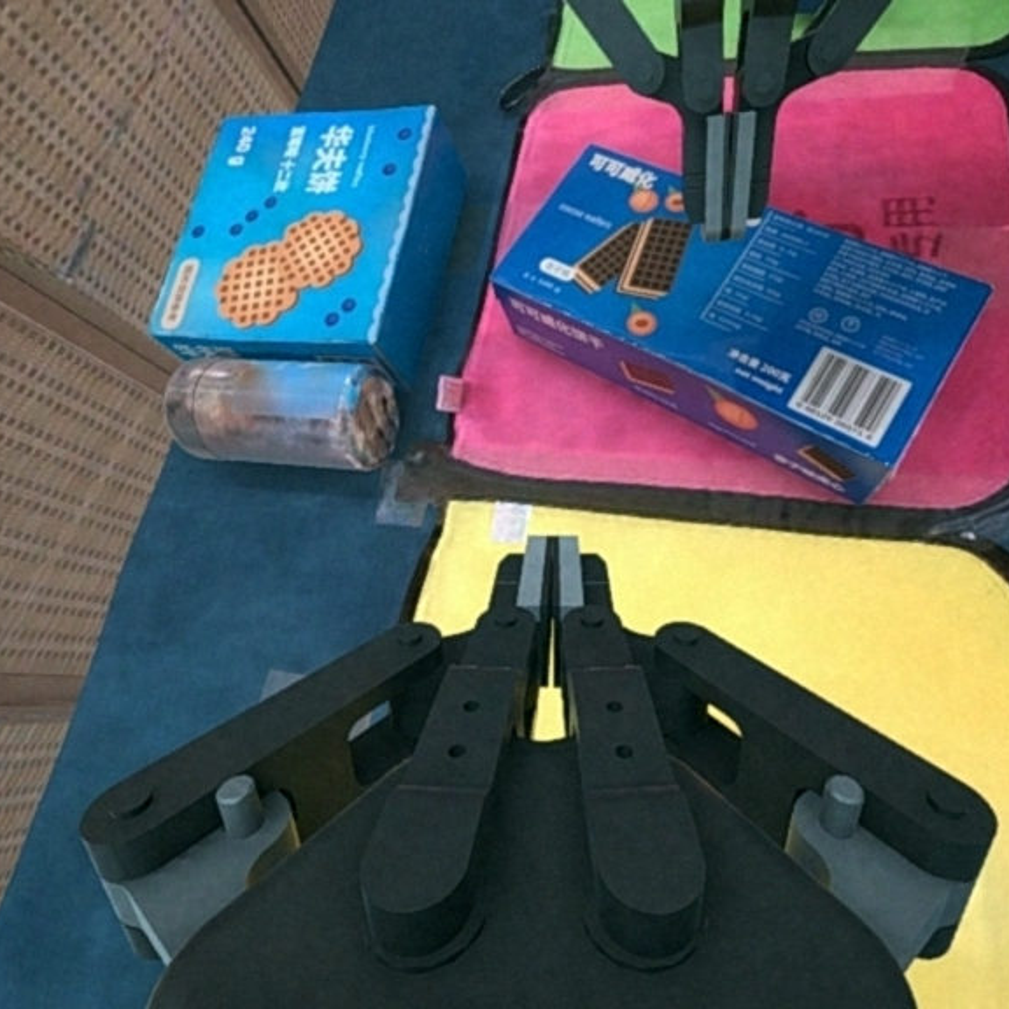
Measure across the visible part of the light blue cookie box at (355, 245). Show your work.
Physical span: about 15.9 cm
Edges: (193, 203), (444, 268)
Apparent span = sqrt((444 - 193)^2 + (268 - 203)^2) = 259 px
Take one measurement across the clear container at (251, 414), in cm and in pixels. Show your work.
Physical span: about 5.5 cm
Edges: (292, 464), (300, 361)
Apparent span = sqrt((300 - 292)^2 + (464 - 361)^2) = 103 px
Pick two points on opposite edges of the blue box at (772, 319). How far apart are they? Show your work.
Physical span: about 21.3 cm
Edges: (541, 205), (933, 399)
Apparent span = sqrt((933 - 541)^2 + (399 - 205)^2) = 437 px
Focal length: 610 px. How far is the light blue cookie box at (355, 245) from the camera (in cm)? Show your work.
Depth = focal length * physical span / apparent span = 610 * 15.9 / 259 = 37.4 cm
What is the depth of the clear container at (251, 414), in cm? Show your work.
Depth = focal length * physical span / apparent span = 610 * 5.5 / 103 = 32.6 cm
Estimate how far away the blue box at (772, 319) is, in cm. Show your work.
Depth = focal length * physical span / apparent span = 610 * 21.3 / 437 = 29.7 cm
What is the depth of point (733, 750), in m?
0.118
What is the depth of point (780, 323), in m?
0.279
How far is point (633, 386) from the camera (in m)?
0.329
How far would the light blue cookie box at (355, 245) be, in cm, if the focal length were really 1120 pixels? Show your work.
Depth = focal length * physical span / apparent span = 1120 * 15.9 / 259 = 68.8 cm
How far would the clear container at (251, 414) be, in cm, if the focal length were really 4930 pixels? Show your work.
Depth = focal length * physical span / apparent span = 4930 * 5.5 / 103 = 263.3 cm
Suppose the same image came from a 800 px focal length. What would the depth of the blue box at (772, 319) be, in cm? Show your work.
Depth = focal length * physical span / apparent span = 800 * 21.3 / 437 = 39.0 cm
